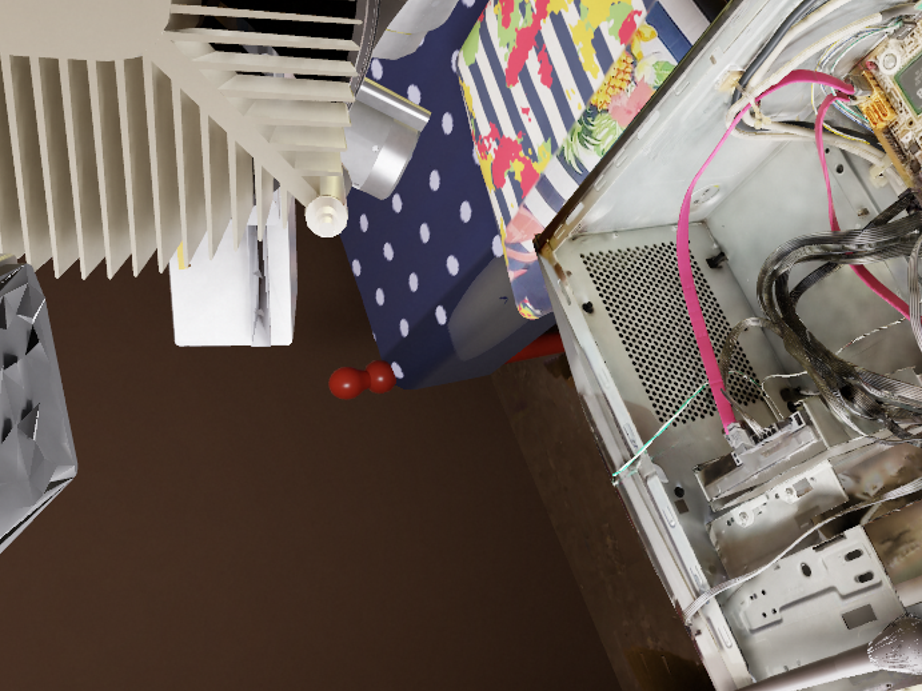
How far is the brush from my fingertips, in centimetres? Roughly 42.9 cm.
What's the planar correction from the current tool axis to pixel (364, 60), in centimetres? Shift it 3.4 cm left and 2.3 cm up.
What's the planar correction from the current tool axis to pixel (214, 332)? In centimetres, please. It's 11.9 cm left and 8.1 cm down in the gripper's frame.
